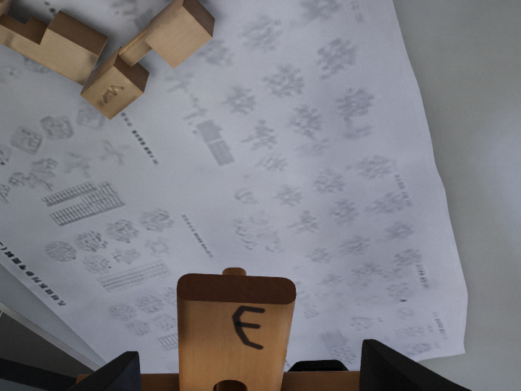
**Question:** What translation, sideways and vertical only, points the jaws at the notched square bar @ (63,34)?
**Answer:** left 3.2 in, then up 2.6 in

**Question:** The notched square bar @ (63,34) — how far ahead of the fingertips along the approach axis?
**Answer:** about 5.9 in

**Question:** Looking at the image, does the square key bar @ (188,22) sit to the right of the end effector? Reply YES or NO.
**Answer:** NO

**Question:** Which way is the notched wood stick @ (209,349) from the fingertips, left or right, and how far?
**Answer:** left 0.4 in

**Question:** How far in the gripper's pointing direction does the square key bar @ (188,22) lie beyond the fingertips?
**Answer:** about 5.7 in

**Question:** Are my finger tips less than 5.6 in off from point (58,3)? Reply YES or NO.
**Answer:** NO

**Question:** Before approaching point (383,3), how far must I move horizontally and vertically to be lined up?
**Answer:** right 2.5 in, then up 3.1 in

